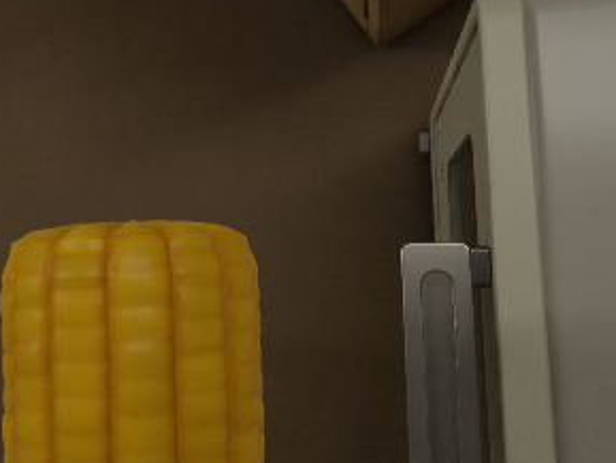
Q: Does the point at x=320, y=212 appear deeper in the image than the point at x=152, y=434? (Y/N)
A: Y
Q: What is the distance between the camera and the point at x=550, y=432?
A: 220 mm
Q: between the point at x=301, y=257 and the point at x=175, y=278 which is further from camera
A: The point at x=301, y=257
Q: Measure the point at x=301, y=257 to the point at x=320, y=212, straight line.
A: 32 mm
